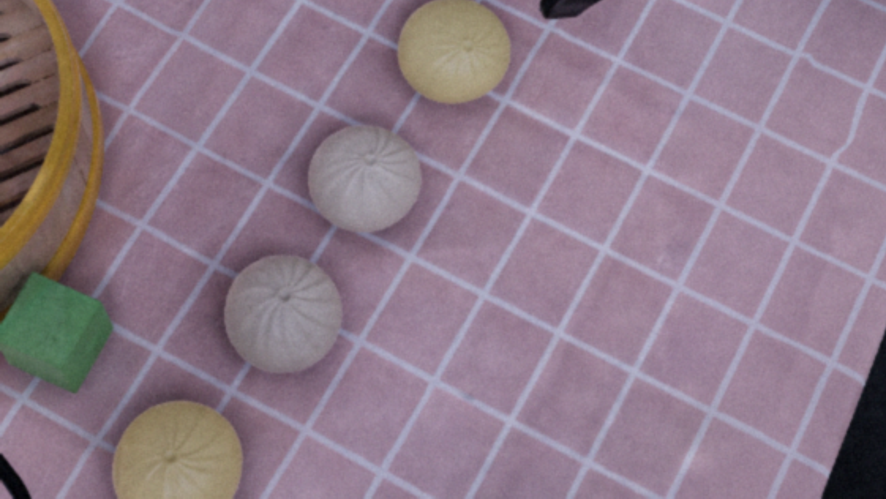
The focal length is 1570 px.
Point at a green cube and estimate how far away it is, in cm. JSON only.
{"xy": [40, 333], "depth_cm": 68.0}
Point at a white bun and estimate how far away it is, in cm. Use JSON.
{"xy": [348, 165], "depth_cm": 71.6}
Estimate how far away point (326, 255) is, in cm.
73.7
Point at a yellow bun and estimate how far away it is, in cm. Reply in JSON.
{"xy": [441, 60], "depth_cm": 74.6}
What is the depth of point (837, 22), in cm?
80.5
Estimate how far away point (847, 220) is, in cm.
75.5
